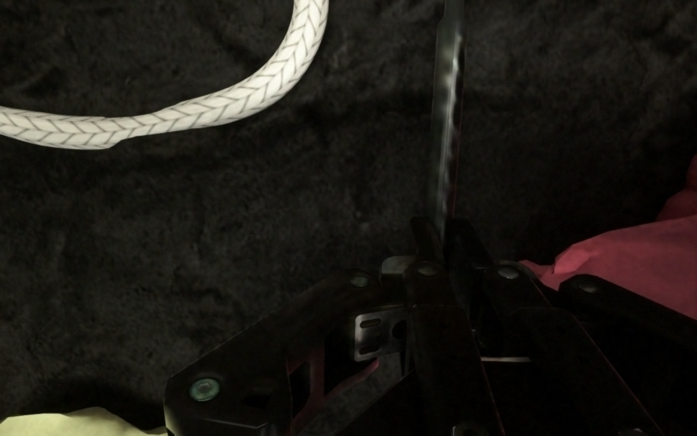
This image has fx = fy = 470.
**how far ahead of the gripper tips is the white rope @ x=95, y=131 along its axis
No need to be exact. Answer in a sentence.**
Only counting the approach direction, the white rope @ x=95, y=131 is forward of the fingertip plane by 0.03 m.

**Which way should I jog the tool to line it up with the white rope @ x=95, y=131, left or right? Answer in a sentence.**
To grasp the white rope @ x=95, y=131, the jaws have to slide left.

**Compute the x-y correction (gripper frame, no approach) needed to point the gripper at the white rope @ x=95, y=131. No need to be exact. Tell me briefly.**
The gripper should go 0.13 m left and 0.03 m up.

